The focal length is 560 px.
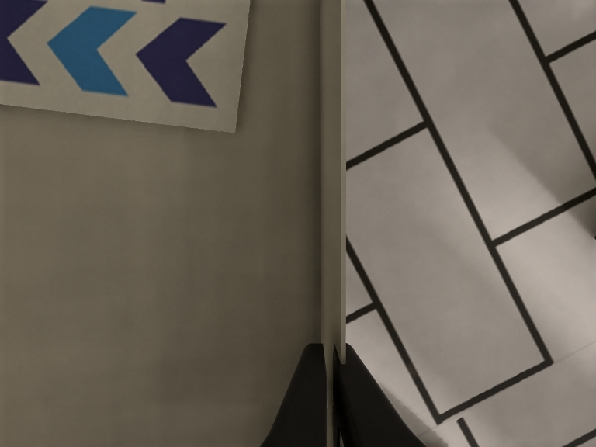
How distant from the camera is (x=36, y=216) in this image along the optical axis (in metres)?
0.13

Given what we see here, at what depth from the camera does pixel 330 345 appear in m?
0.11

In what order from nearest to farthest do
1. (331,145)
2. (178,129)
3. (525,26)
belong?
(331,145) < (178,129) < (525,26)

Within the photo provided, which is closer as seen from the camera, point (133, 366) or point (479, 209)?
point (133, 366)

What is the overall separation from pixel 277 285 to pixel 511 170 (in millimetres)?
207

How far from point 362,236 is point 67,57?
19.8 cm

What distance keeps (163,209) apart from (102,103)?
0.03 m

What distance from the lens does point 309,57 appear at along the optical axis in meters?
0.13

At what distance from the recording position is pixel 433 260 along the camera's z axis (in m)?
0.30

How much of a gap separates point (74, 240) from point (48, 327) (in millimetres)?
22

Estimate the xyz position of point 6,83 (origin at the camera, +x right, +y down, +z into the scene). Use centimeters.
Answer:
(-6.7, -3.2, 12.8)

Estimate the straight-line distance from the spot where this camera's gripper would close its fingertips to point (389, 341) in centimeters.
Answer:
20.1

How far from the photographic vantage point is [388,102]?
29.4 centimetres

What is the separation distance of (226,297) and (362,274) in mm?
175

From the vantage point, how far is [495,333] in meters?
0.30

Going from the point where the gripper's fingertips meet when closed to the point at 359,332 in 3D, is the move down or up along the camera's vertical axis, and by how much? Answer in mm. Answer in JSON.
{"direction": "down", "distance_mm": 31}

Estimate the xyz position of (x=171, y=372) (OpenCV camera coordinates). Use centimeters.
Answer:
(-3.0, 3.6, 13.4)

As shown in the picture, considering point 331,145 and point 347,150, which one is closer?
point 331,145

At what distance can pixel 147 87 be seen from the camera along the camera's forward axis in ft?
0.42

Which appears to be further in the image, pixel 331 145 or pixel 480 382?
pixel 480 382

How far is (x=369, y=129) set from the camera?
0.967 feet

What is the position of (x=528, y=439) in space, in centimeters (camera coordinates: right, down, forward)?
(12.7, 12.0, 31.0)

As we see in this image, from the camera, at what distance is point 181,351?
5.28 inches

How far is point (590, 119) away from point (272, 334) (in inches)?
9.58

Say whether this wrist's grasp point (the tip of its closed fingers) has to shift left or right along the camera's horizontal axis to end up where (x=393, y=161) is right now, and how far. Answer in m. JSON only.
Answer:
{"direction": "right", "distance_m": 0.045}

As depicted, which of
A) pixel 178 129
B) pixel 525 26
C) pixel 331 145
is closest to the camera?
pixel 331 145

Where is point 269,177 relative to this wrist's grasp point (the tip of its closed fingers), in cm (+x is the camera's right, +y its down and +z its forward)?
(-1.2, -3.9, 2.1)
